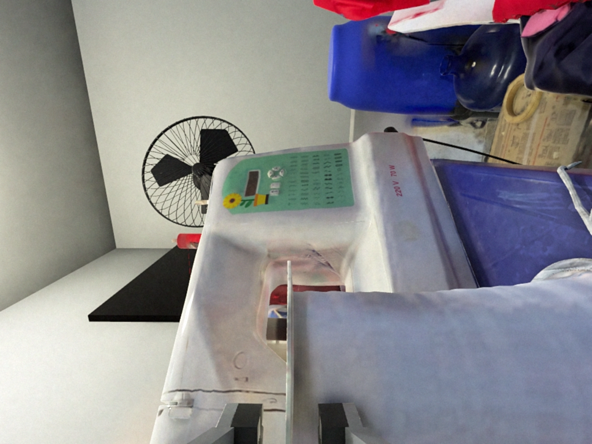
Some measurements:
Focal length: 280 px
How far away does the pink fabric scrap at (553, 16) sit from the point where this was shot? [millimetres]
432mm
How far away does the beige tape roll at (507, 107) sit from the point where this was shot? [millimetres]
691mm
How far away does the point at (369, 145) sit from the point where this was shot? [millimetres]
364mm
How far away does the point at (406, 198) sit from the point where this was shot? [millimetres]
310mm
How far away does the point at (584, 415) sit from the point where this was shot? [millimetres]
111mm
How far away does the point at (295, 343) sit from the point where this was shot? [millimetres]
126mm
